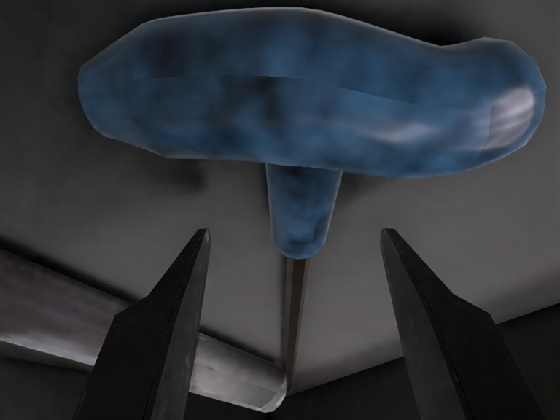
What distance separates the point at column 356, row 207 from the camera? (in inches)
4.8
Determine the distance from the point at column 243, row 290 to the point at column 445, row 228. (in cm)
9.3
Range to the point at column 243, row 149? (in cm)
6.5
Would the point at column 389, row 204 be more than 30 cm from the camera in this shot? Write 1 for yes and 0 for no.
0
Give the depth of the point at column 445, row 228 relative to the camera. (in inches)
5.1
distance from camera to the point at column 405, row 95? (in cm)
5.5
